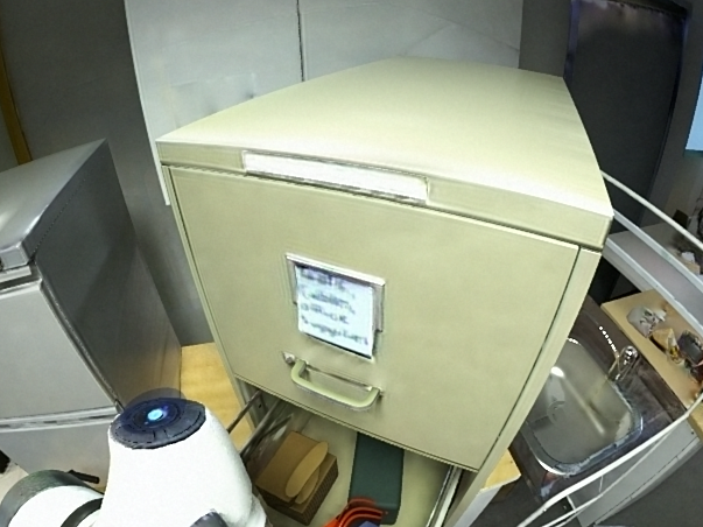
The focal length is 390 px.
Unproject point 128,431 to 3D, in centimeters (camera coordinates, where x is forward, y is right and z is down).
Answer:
(19.6, -13.6, 10.2)

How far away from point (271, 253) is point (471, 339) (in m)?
0.183

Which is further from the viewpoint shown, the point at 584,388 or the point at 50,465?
the point at 584,388

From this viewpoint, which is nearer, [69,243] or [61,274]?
[61,274]

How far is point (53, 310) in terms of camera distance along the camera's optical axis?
1.411 feet

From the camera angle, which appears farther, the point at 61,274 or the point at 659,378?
the point at 659,378

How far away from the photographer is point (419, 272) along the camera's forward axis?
27.6 centimetres

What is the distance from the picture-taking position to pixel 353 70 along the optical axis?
0.611 meters

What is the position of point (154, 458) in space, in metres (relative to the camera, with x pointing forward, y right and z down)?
(0.183, -0.112, 0.111)

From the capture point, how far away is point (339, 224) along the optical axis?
0.284 m

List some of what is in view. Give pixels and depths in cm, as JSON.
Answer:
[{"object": "white tubular rack", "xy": [553, 450], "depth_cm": 95.2}, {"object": "paper note", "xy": [350, 323], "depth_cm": 33.1}]

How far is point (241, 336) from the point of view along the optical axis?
0.442 meters

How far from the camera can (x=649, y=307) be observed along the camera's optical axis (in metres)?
1.206

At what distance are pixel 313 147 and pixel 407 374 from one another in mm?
214

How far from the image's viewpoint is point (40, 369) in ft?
1.541

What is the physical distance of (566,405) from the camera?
1.077 meters

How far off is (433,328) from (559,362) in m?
1.128

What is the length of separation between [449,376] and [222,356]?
1.055 feet
